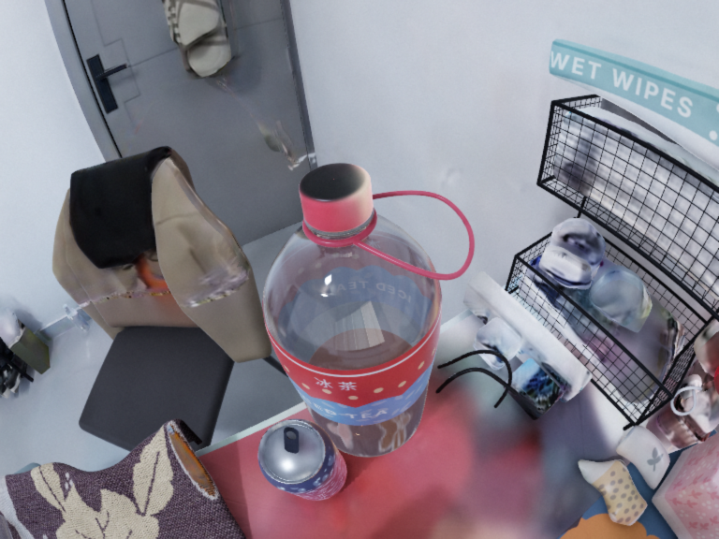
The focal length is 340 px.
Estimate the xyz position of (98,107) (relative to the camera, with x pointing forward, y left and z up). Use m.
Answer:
(0.924, 1.000, 0.623)

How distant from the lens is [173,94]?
105.9 cm

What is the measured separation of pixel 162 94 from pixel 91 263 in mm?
772

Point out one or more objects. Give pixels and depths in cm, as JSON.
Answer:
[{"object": "purple drink can", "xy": [304, 466], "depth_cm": 22.6}, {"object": "large drink bottle", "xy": [325, 339], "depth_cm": 15.6}, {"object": "teal packet", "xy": [602, 72], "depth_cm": 22.8}]

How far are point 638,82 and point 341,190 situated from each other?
0.301 metres

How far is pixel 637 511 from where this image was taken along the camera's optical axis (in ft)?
0.691

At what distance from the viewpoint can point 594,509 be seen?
0.241 meters

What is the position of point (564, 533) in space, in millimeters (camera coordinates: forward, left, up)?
(232, -214, -277)

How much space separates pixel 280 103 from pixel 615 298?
1.412 m

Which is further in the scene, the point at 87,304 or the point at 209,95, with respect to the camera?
the point at 209,95

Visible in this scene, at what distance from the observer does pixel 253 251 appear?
5.474 feet

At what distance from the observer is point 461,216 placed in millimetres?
168

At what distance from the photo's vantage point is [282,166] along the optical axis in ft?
4.994

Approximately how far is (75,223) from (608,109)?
971 mm

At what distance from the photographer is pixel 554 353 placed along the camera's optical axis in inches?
12.95

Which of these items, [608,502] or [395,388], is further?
[608,502]

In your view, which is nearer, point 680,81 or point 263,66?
point 680,81

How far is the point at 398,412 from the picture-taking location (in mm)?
219
